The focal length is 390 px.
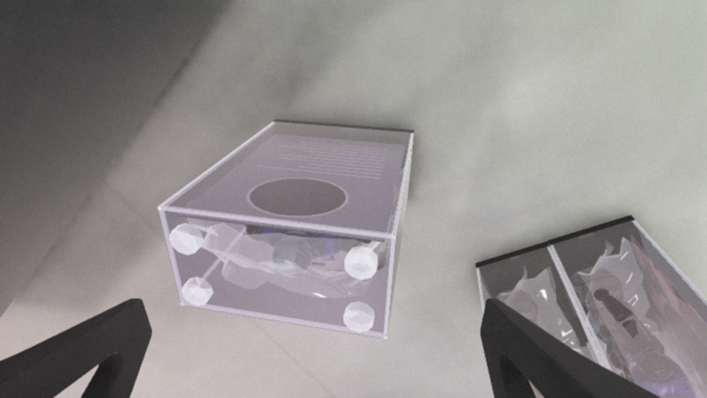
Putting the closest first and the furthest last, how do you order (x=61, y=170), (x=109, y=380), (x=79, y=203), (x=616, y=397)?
(x=616, y=397) → (x=109, y=380) → (x=61, y=170) → (x=79, y=203)

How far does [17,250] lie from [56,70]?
156 millimetres

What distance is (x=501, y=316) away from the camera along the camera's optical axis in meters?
0.10

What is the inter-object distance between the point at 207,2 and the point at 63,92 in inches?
2.55

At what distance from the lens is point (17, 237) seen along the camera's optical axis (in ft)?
0.65

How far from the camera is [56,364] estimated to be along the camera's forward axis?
8.0 cm

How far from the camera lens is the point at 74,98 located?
0.444 feet

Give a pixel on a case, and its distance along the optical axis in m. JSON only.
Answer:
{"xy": [269, 199], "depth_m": 0.142}

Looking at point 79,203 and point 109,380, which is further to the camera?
point 79,203

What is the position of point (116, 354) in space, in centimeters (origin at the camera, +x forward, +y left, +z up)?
(10.0, 6.2, -4.0)

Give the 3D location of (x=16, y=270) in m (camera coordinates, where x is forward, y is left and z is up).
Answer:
(0.244, 0.214, -0.045)

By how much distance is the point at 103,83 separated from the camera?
143mm

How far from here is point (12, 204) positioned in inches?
6.48

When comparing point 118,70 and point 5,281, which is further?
point 5,281

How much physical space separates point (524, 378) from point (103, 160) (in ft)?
0.73

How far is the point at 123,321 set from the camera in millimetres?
102

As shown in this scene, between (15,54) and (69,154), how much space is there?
8.4 centimetres

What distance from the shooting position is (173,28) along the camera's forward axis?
0.15 metres
